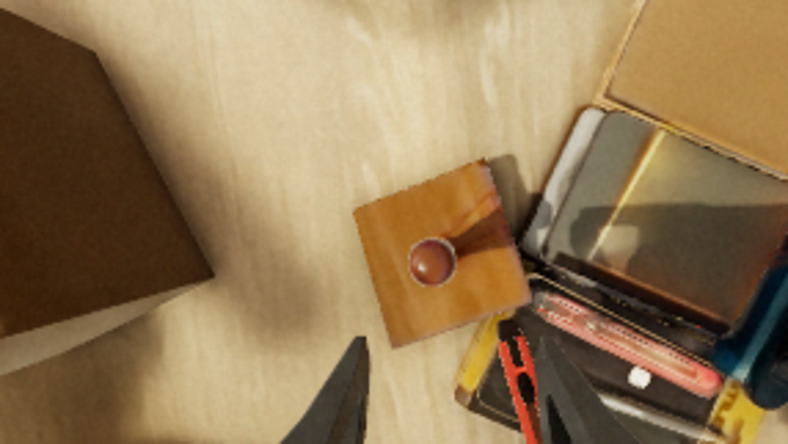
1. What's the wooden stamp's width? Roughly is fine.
My estimate is 8 centimetres.
